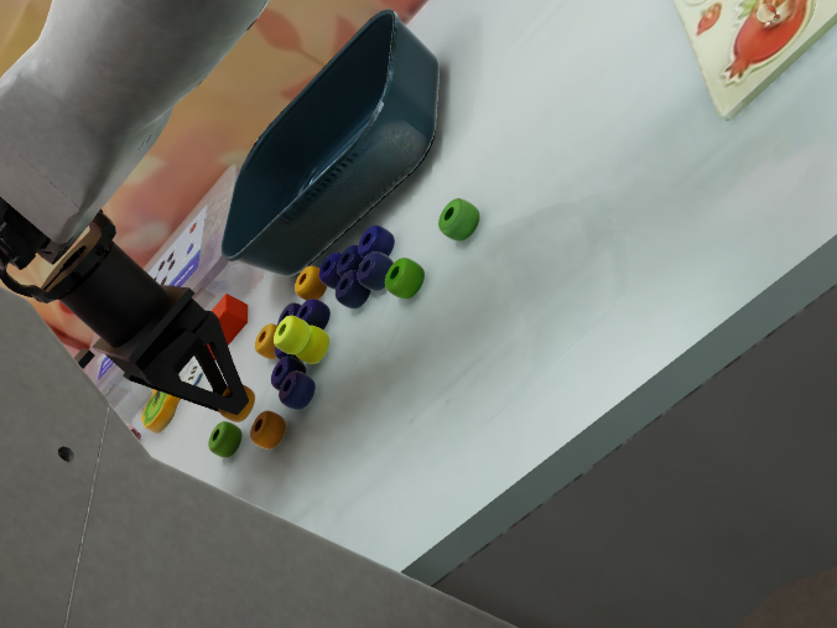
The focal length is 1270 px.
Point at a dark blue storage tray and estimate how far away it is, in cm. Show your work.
Position in the image: (344, 110)
Opposite edges: (233, 261), (432, 52)
Apparent span = √((432 - 233)² + (261 - 52)²) = 289 px
Physical span ≈ 23.9 cm
Distance from the camera = focal length · physical span / apparent span = 1270 · 23.9 / 289 = 105.0 cm
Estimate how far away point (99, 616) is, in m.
0.510
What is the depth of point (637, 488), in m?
0.695
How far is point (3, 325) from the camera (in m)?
0.583
